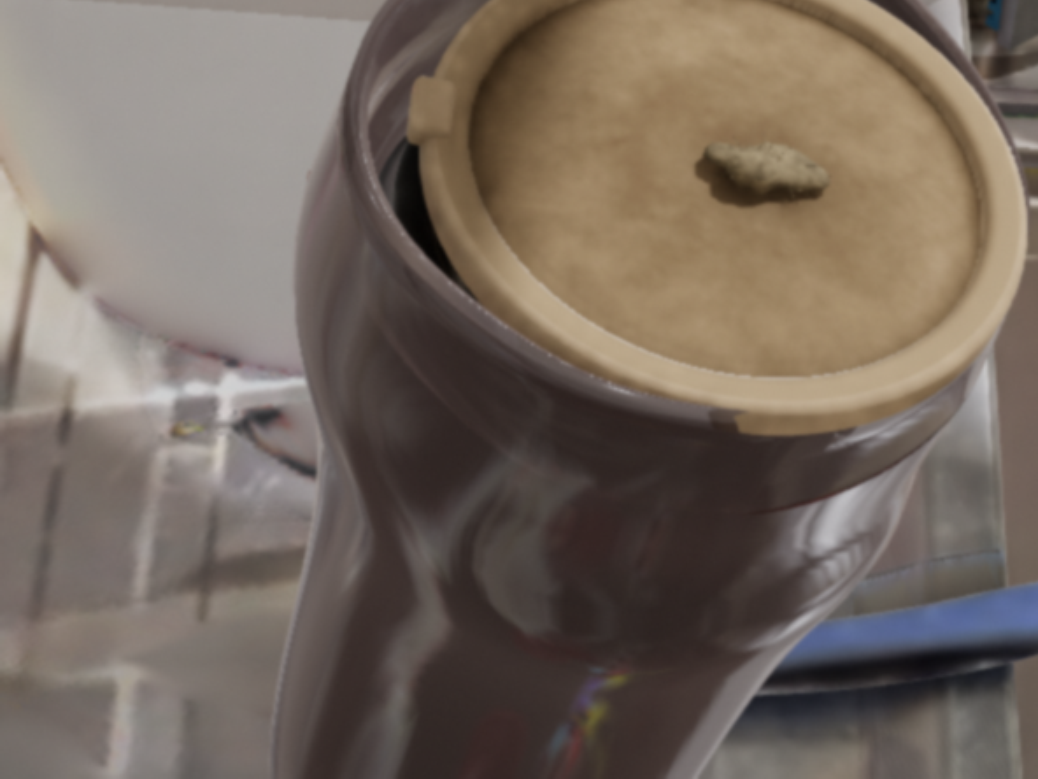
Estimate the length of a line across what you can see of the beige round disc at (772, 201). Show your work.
Physical span ~ 9.9 cm
Endpoints: (434, 70), (1015, 296)
Span in pixels = sqrt((1015 - 434)**2 + (296 - 70)**2) = 623 px
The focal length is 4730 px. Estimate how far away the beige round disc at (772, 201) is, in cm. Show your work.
Distance = focal length * physical span / span in pixels = 4730 * 9.9 / 623 = 75.2 cm
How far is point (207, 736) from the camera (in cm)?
100.3
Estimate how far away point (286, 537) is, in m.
1.054
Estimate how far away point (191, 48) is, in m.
1.191
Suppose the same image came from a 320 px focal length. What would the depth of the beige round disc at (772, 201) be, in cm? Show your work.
Distance = focal length * physical span / span in pixels = 320 * 9.9 / 623 = 5.1 cm
